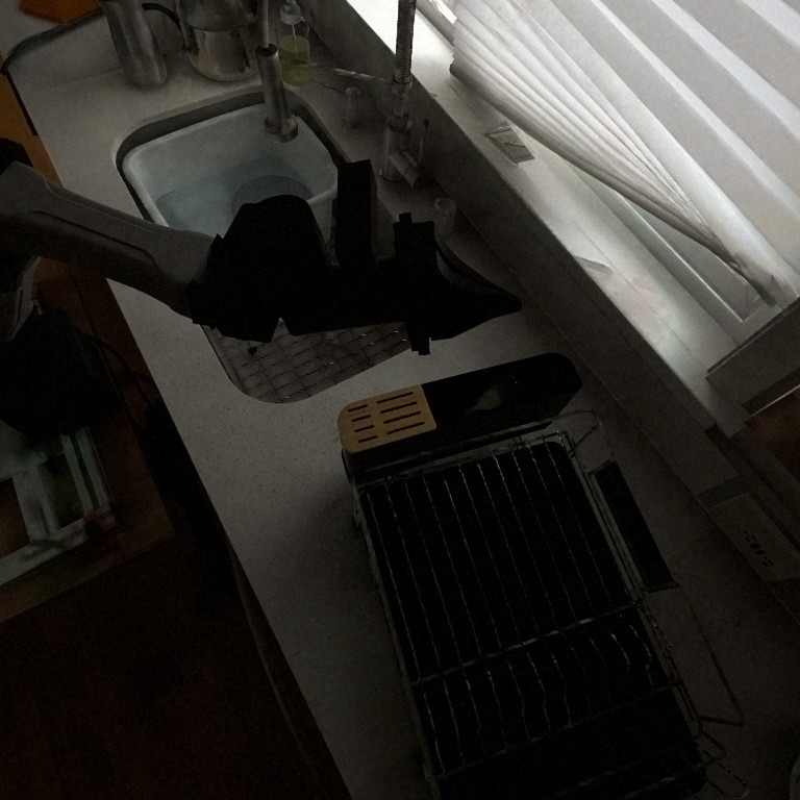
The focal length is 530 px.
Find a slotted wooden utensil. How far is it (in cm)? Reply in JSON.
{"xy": [384, 415], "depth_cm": 61.6}
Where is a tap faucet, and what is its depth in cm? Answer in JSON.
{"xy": [394, 157], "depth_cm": 97.4}
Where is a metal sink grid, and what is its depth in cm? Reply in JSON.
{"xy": [251, 351], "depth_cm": 109.9}
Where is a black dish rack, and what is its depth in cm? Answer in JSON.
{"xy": [527, 627], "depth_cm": 66.4}
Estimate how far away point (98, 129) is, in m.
1.04
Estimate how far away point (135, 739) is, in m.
1.38
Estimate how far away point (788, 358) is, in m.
0.59
